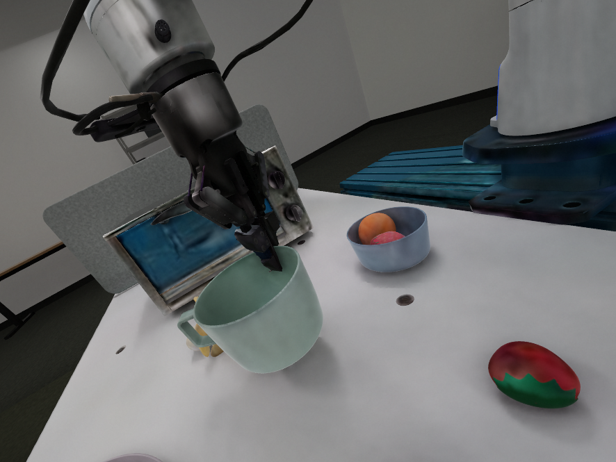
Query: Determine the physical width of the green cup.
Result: Probably around 4.4 inches.
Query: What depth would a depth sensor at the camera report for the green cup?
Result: I'd say 9.1 inches.
